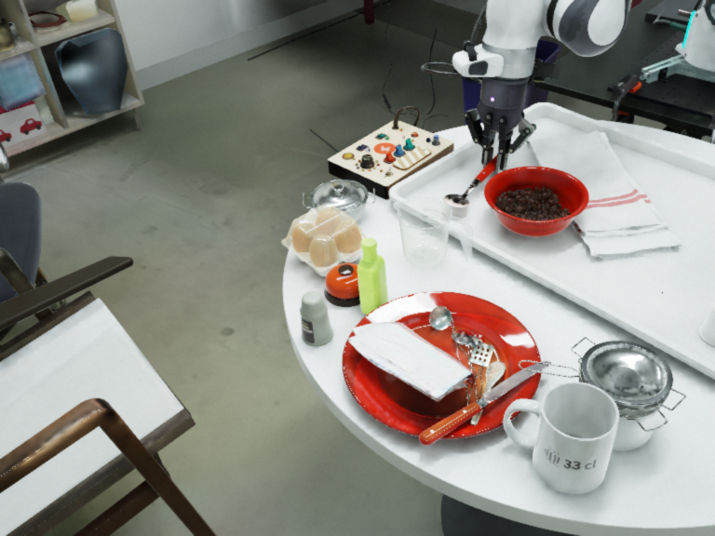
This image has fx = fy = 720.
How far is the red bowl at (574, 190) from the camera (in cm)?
111.2
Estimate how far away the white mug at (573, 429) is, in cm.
84.1
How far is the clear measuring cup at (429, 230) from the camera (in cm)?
108.0
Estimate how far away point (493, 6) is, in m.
1.116
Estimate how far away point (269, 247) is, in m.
2.390
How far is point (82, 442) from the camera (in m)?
1.322
